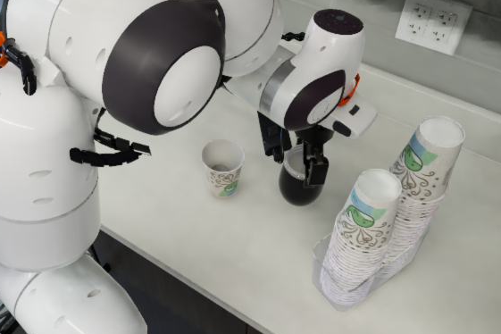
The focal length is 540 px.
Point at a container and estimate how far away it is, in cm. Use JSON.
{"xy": [346, 304], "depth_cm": 93.8}
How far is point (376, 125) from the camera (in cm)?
123.1
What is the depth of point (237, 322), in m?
1.10
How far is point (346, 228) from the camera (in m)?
0.82
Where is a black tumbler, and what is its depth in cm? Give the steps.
Location: (300, 199)
Endpoints: (278, 178), (316, 200)
Span in pixels = √((316 - 278)² + (200 - 178)²) = 44 px
Physical span ≈ 8.2 cm
Depth = focal length × physical span / span in pixels = 540 × 8.2 / 44 = 100.6 cm
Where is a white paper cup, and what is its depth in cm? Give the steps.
Location: (211, 158)
Endpoints: (218, 138), (233, 195)
Span in pixels = √((233 - 218)² + (195 - 138)²) = 59 px
Physical span ≈ 12.7 cm
Depth = focal length × physical span / span in pixels = 540 × 12.7 / 59 = 116.2 cm
